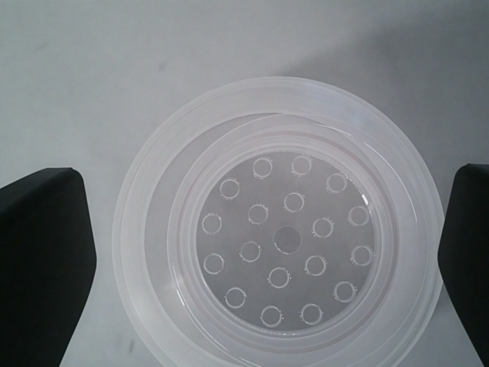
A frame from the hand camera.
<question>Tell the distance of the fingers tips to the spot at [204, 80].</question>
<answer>79 millimetres</answer>
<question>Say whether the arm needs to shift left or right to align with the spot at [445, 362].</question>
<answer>right</answer>
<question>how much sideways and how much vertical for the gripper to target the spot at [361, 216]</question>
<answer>31 millimetres right / 33 millimetres down</answer>
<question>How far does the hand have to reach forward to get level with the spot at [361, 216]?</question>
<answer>53 millimetres</answer>
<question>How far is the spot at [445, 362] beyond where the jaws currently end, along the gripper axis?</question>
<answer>29 millimetres</answer>
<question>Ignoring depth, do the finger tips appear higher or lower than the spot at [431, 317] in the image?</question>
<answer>higher</answer>
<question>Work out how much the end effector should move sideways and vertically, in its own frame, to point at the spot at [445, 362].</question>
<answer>55 millimetres right / 69 millimetres down</answer>
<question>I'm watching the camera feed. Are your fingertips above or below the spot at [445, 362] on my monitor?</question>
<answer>above</answer>
